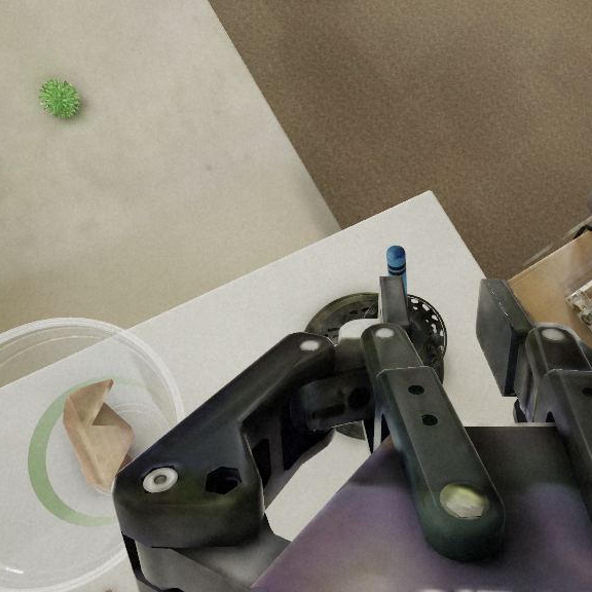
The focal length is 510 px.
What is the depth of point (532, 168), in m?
1.717
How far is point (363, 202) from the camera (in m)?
1.576
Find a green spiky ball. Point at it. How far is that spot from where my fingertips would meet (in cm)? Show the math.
Where the fingertips would meet: pixel (437, 307), depth ≈ 17.2 cm
Green spiky ball: pixel (65, 105), depth ≈ 54.7 cm
Forward = object depth - fingertip depth = 54.7 - 17.2 = 37.5 cm
Right of the fingertips ≈ -33.4 cm
Down from the fingertips ≈ -20.8 cm
Total distance = √(forward² + right² + down²) = √(37.5² + (-33.4)² + (-20.8)²) = 54.4 cm
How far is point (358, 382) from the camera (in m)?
0.122
